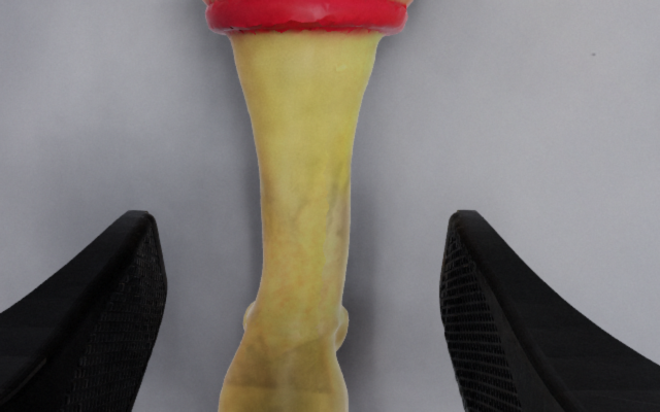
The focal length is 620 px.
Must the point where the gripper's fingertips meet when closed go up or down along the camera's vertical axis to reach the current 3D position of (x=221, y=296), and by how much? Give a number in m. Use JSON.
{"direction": "down", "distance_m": 0.025}

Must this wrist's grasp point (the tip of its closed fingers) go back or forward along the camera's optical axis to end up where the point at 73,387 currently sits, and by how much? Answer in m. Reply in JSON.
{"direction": "back", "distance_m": 0.043}

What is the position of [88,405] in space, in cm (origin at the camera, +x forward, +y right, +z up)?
(9.4, -3.6, -3.0)

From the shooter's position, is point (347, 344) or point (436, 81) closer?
point (436, 81)

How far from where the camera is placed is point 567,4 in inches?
6.75

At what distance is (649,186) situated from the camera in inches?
6.78

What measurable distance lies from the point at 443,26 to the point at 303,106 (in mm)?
59

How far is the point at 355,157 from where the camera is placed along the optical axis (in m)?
0.20

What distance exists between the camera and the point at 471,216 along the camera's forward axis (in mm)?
121

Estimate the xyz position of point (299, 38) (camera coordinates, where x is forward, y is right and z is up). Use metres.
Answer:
(0.146, -0.007, 0.039)

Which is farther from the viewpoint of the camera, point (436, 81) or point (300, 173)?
point (436, 81)

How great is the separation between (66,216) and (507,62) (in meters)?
0.18

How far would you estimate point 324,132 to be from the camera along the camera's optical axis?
0.518ft

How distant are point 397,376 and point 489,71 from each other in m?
0.10

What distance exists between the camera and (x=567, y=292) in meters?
0.19

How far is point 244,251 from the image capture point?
22.5cm

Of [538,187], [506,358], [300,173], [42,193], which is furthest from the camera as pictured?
[42,193]

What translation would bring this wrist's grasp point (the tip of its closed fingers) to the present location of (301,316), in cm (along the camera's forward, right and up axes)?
(4.1, -0.2, -2.2)

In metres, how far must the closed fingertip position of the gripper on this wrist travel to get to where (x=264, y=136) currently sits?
0.04

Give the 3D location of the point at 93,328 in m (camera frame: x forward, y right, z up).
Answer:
(0.096, -0.036, -0.019)

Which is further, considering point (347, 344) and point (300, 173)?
point (347, 344)

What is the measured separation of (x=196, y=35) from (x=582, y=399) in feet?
0.60

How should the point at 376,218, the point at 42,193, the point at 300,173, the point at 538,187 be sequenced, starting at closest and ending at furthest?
the point at 300,173 < the point at 538,187 < the point at 376,218 < the point at 42,193

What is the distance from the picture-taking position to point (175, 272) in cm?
23.9

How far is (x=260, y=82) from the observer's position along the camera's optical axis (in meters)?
0.15

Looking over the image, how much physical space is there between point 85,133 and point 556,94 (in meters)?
0.17

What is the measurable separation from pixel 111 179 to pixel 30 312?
0.16 metres
